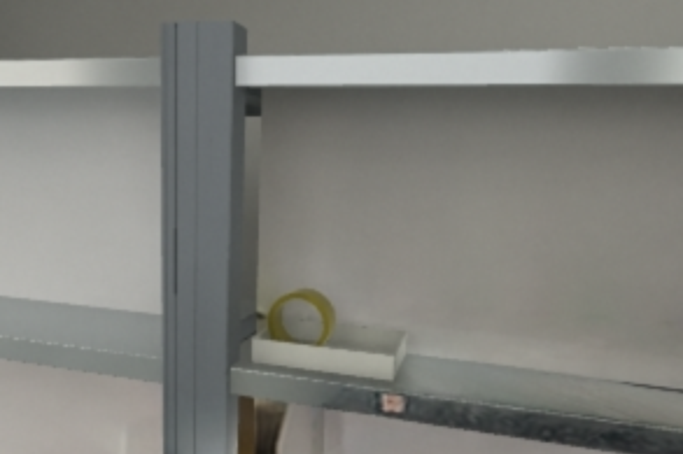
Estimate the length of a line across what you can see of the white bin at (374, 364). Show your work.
Actual size: about 20.8 cm
Edge pixels: (252, 339), (402, 356)
Size in pixels = sqrt((402 - 252)^2 + (356 - 339)^2) = 151 px
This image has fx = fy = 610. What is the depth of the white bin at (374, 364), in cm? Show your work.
Distance = focal length * actual size / size in pixels = 610 * 20.8 / 151 = 84.0 cm
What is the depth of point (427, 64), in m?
0.673
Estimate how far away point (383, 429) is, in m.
0.955
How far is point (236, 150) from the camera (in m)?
0.767
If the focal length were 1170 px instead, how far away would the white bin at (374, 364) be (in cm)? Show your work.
Distance = focal length * actual size / size in pixels = 1170 * 20.8 / 151 = 161.2 cm
